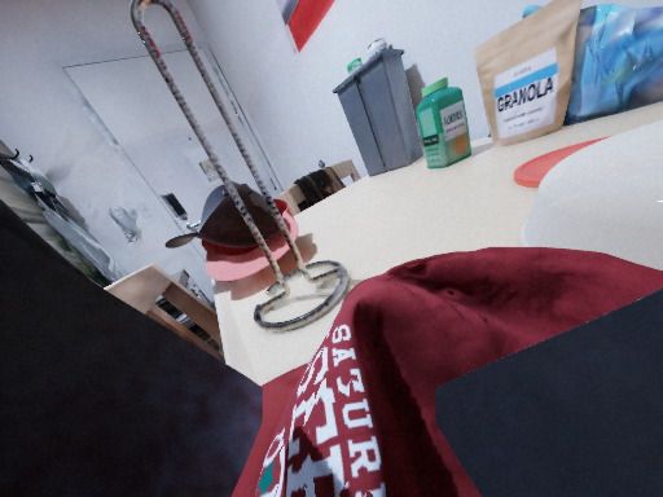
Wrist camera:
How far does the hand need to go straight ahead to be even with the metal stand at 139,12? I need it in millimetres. 103
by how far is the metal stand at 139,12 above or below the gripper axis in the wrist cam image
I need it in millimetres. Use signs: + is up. 242
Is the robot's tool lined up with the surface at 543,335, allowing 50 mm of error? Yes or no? no
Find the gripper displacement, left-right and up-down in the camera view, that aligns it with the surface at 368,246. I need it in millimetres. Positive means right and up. (51, 52)
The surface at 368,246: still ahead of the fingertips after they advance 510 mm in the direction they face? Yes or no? no
